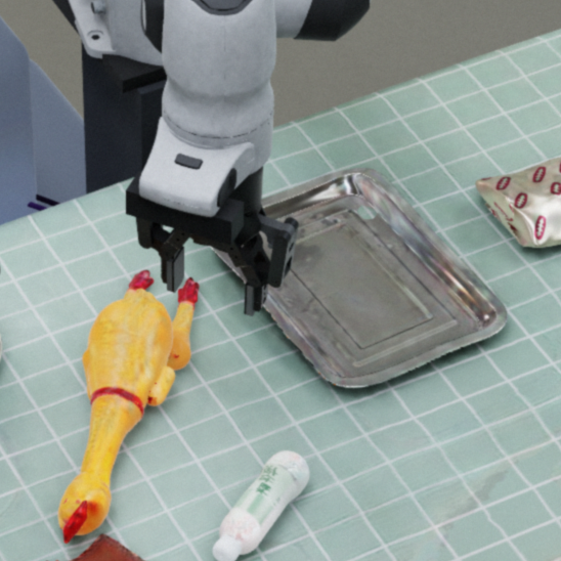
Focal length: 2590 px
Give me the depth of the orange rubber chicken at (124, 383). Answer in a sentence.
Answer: The range from the camera to the orange rubber chicken at (124, 383) is 2.19 metres.
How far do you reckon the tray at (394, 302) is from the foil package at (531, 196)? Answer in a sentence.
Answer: The foil package at (531, 196) lies at a distance from the tray at (394, 302) of about 0.17 metres.
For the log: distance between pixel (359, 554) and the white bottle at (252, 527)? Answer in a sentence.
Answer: The Euclidean distance from pixel (359, 554) to the white bottle at (252, 527) measures 0.10 metres.
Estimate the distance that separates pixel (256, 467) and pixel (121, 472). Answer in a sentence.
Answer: The direct distance between pixel (256, 467) and pixel (121, 472) works out to 0.11 metres.
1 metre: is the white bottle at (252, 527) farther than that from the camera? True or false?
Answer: True.
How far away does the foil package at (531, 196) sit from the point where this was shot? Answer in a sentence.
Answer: The distance between the lens and the foil package at (531, 196) is 2.39 metres.
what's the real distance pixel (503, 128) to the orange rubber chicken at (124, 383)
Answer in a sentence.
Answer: The distance of pixel (503, 128) from the orange rubber chicken at (124, 383) is about 0.53 metres.
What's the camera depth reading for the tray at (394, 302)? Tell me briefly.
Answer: The tray at (394, 302) sits 2.34 metres from the camera.
